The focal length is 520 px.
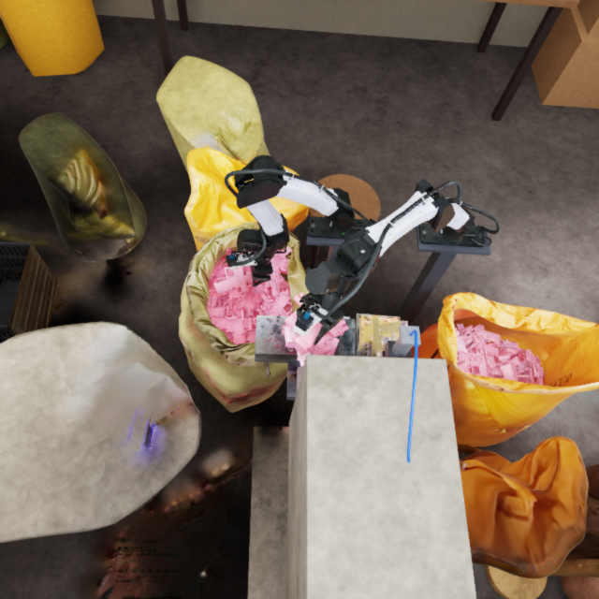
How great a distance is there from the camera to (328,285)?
111.1cm

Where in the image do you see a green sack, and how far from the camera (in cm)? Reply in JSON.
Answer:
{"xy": [76, 200], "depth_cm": 204.6}

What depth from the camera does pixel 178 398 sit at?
1542 millimetres

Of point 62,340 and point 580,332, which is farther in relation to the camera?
point 580,332

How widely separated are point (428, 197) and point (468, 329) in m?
0.994

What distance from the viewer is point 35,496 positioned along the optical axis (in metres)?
1.379

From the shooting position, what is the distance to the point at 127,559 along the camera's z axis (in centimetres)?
190.0

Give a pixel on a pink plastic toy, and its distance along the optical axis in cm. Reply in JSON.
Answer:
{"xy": [480, 363], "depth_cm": 194.9}

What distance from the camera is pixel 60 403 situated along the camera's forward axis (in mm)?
1496

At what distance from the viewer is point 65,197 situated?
2059mm

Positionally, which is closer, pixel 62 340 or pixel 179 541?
pixel 62 340

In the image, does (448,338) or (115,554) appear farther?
(115,554)

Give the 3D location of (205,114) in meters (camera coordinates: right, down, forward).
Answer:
(-0.357, -0.702, 1.973)

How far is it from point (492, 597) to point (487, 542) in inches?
28.27

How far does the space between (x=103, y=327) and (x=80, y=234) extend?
0.771 meters

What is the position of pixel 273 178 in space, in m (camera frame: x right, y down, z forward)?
(-0.064, -0.300, 1.287)

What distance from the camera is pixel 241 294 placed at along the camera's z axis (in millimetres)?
1744

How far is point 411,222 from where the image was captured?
1167 mm

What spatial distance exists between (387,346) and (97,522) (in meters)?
0.890
